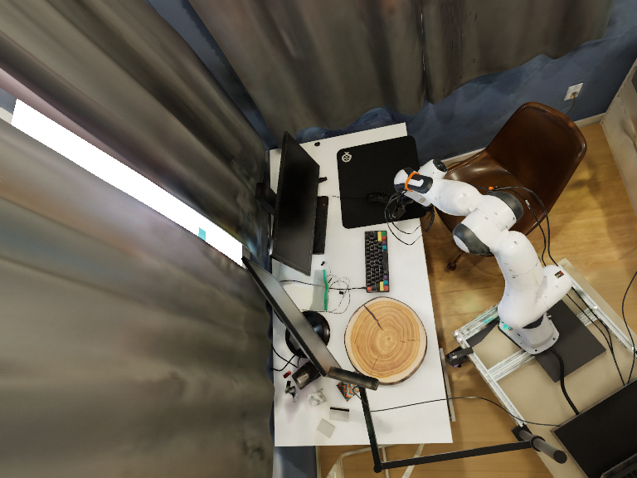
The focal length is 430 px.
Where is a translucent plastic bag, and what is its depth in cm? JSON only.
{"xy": [318, 287], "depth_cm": 201.9}
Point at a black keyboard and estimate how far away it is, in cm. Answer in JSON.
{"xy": [377, 273], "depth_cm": 194.0}
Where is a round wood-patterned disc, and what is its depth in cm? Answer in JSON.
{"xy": [386, 325], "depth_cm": 181.4}
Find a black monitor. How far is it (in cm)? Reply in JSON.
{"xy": [299, 329], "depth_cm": 160.6}
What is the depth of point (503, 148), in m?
2.174
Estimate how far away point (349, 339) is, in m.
1.842
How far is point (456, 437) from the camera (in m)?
2.317
